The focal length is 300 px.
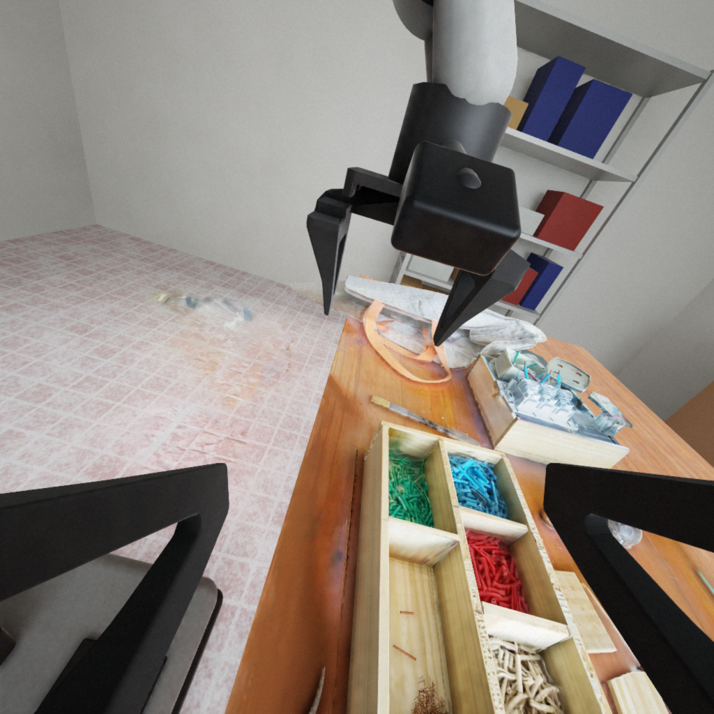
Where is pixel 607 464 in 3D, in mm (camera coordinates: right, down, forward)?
(341, 147, 406)

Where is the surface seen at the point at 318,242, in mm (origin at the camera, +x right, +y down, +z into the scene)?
(-23, -70, 185)

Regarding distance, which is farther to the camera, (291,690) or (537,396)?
(537,396)

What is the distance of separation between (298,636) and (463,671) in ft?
0.342

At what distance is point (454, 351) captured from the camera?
0.572 m

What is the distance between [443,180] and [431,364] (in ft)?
1.518

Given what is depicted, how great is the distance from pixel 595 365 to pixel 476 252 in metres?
0.923

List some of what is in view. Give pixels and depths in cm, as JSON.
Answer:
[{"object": "wooden compartment box", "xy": [424, 556], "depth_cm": 23.7}, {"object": "light grey electrical component", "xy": [523, 399], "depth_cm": 39.3}, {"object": "wooden crate", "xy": [536, 449], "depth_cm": 39.9}, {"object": "red plastic sleeves", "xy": [498, 593], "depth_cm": 22.5}]

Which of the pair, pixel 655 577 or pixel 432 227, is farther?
pixel 655 577

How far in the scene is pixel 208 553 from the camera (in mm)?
73

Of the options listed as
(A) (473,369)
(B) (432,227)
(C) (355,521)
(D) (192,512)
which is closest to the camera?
(D) (192,512)

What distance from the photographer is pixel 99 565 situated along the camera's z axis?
0.618m

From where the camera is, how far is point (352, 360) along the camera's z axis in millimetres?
481

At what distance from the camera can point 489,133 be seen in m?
0.154

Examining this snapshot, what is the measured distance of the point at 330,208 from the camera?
190 mm

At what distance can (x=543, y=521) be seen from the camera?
0.331 metres

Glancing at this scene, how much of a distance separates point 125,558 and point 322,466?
664mm

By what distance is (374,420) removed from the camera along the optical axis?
1.262 ft
